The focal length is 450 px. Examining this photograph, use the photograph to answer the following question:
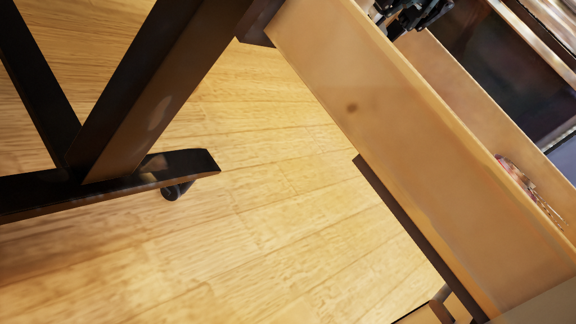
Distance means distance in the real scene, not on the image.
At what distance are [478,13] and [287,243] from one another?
1114mm

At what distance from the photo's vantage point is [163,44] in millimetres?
594

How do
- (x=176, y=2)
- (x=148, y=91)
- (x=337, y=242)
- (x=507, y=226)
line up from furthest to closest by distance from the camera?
(x=337, y=242)
(x=148, y=91)
(x=176, y=2)
(x=507, y=226)

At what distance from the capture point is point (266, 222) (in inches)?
50.43

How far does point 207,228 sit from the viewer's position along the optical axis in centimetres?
112.4

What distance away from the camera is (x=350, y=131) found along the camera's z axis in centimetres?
51.0

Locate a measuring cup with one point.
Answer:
(531, 184)

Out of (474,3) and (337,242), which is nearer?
(337,242)

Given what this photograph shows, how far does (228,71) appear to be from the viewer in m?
1.707

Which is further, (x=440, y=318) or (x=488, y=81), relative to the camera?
(x=488, y=81)

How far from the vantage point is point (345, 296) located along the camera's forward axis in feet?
4.235

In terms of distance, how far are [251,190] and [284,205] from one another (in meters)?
0.121

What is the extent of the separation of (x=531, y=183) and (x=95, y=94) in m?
1.029

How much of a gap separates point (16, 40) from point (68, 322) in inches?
21.84

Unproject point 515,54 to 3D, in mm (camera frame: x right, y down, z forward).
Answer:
(811, -384, 1610)

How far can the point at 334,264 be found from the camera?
1354 millimetres

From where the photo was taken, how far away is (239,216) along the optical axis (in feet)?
4.013

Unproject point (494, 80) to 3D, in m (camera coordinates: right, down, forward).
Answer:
(0.758, -0.301, 1.660)
